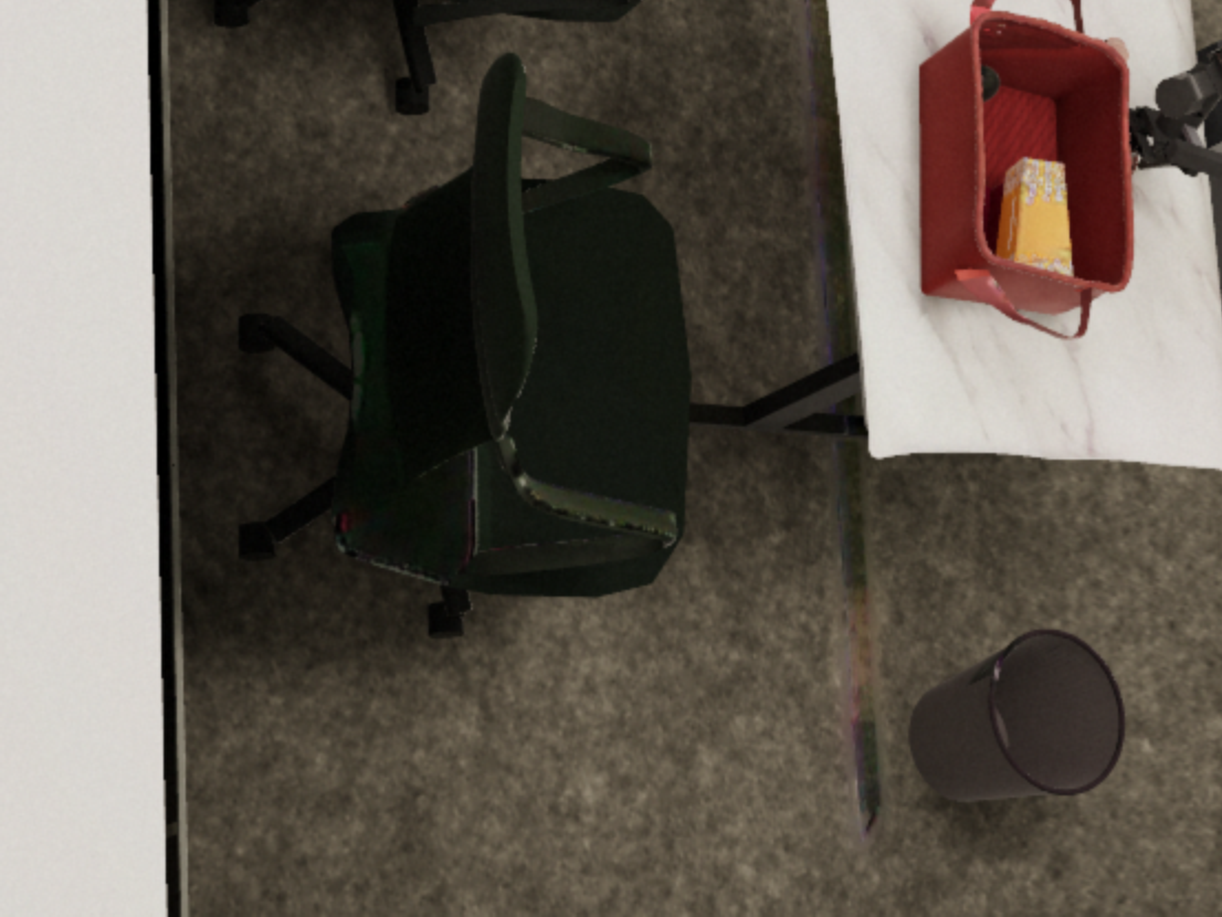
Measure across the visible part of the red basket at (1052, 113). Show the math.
Actual size: about 29.3 cm
Edge pixels: (919, 160), (1130, 160)
Apparent size = 1130 - 919 = 211 px
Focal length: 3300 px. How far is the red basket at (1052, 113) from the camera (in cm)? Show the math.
Distance = focal length * actual size / apparent size = 3300 * 29.3 / 211 = 458.2 cm
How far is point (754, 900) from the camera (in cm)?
493.8
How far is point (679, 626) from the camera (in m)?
5.00
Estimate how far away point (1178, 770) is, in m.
5.44
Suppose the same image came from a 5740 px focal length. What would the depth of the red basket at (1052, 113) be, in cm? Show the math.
Distance = focal length * actual size / apparent size = 5740 * 29.3 / 211 = 797.1 cm
